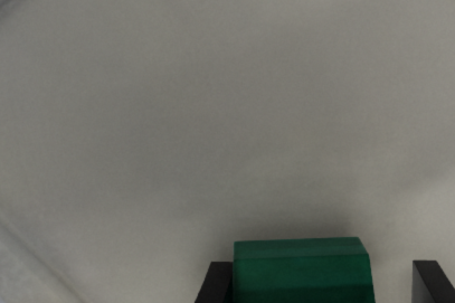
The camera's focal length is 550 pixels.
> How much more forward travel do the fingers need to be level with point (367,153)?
1.4 cm
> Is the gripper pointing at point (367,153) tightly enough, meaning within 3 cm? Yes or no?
no
